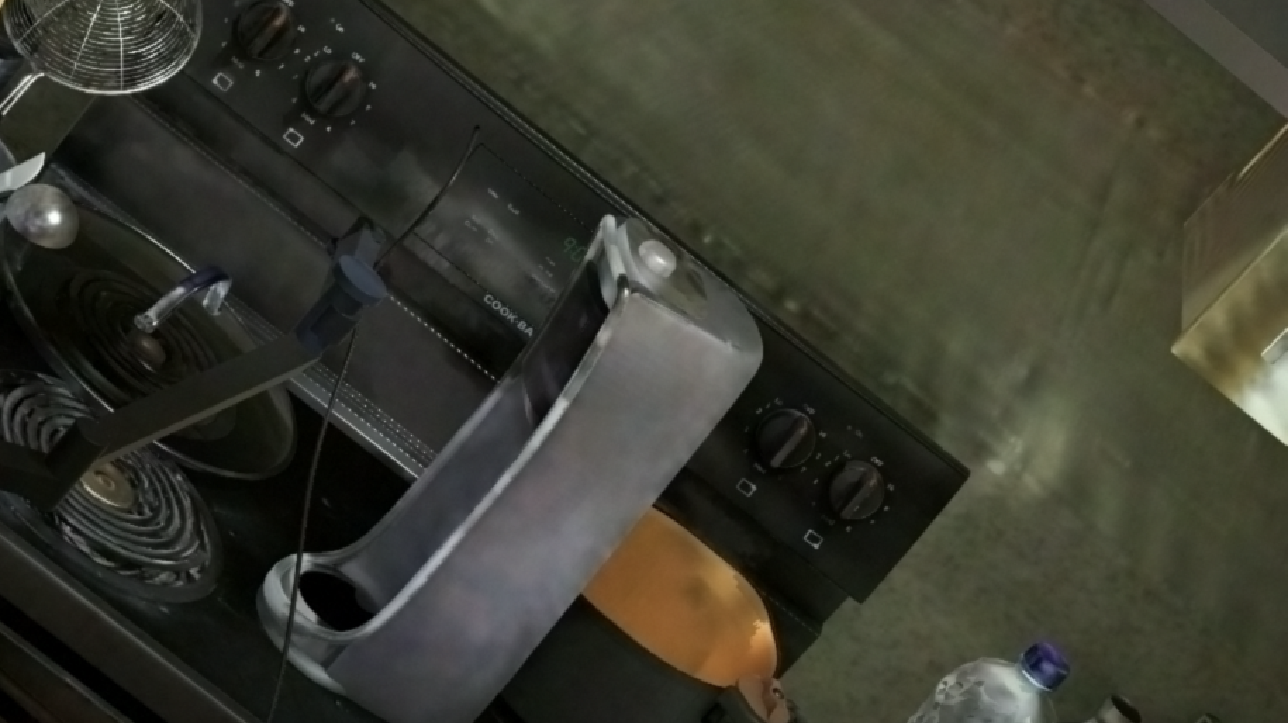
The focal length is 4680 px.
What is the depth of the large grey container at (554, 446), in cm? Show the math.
True size: about 42.9 cm
Edge pixels: (339, 693), (707, 272)
Size in the image = sqrt((707 - 339)^2 + (693 - 272)^2) = 559 px
Depth = focal length * true size / size in the image = 4680 * 42.9 / 559 = 359.2 cm
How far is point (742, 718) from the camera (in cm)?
363.1
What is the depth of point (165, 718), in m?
3.410
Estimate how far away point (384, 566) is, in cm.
361.7
